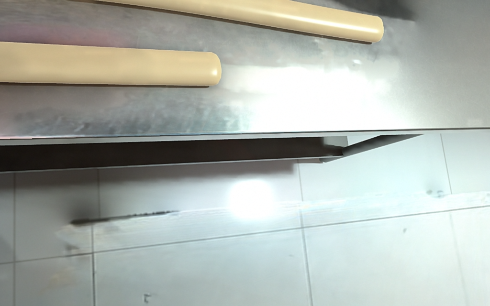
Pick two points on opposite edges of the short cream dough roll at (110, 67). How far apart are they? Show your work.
Real span ≈ 5.6 cm
Edges: (110, 84), (111, 47)
Span in pixels = √((111 - 110)² + (84 - 47)²) = 37 px
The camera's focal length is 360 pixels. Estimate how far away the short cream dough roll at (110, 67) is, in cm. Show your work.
Distance from the camera = focal length · real span / span in pixels = 360 · 5.6 / 37 = 54.5 cm
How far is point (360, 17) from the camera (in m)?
0.717
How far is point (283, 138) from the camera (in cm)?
133.6
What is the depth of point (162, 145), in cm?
118.5
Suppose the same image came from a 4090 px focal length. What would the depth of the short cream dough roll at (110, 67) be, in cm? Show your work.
Distance from the camera = focal length · real span / span in pixels = 4090 · 5.6 / 37 = 619.0 cm
